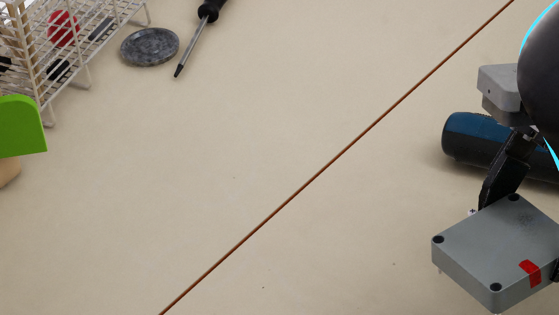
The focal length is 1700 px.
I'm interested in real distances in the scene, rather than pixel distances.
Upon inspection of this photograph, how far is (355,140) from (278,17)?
0.200 m

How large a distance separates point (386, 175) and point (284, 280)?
143 millimetres

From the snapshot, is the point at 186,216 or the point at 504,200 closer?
the point at 504,200

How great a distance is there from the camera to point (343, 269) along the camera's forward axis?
4.311ft

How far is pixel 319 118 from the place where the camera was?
1.463 metres

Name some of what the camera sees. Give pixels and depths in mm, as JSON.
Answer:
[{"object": "grey lid", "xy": [498, 266], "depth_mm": 1162}, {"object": "small grey round disc", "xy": [134, 51], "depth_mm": 1562}, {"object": "wire rack", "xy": [140, 5], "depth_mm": 1576}]

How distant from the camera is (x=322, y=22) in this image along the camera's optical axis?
5.160ft

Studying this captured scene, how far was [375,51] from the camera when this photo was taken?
1.529m

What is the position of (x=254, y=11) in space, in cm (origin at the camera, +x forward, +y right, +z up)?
(159.9, -2.3, 13.7)

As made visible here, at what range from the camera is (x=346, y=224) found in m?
1.354

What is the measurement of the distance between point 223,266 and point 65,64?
27.5cm

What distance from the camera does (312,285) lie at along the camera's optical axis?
1304 mm

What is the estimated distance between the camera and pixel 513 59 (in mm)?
1499

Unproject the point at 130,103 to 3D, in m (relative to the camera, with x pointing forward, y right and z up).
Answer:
(1.508, -0.132, 0.048)

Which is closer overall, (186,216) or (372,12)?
(186,216)

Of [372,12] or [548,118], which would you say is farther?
[372,12]

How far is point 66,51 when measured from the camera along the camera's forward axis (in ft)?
5.021

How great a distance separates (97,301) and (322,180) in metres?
0.216
